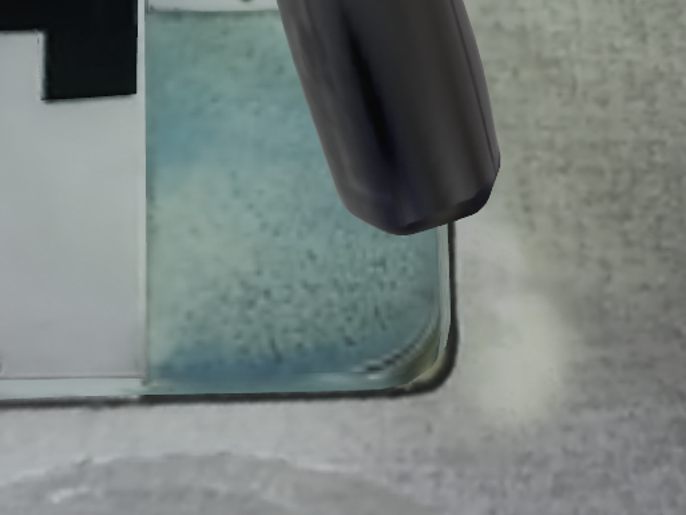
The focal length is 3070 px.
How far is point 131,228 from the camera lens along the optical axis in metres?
0.60

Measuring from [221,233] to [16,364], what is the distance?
0.157ft

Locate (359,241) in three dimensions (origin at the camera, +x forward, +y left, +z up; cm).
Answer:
(60.0, -0.3, 0.3)

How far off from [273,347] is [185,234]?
0.03m

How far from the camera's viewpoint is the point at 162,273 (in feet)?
1.96

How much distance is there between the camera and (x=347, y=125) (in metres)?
0.43

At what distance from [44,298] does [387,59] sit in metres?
0.19

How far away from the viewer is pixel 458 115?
43.0cm

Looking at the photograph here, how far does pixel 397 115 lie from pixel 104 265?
0.590 ft

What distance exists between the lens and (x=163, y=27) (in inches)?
24.34

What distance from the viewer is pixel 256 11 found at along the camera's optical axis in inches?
24.42

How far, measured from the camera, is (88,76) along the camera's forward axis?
0.61 meters

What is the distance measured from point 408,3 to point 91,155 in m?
0.20

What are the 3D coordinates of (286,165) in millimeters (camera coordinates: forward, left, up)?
(606, 11, 18)

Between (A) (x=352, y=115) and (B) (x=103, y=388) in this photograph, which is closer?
(A) (x=352, y=115)

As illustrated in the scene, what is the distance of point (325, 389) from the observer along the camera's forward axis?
595mm

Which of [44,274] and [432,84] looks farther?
[44,274]

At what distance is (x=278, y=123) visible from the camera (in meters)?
0.61

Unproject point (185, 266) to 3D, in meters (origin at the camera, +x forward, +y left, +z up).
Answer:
(0.597, 0.031, -0.002)

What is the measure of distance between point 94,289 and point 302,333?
0.04 metres

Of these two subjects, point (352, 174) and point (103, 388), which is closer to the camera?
point (352, 174)
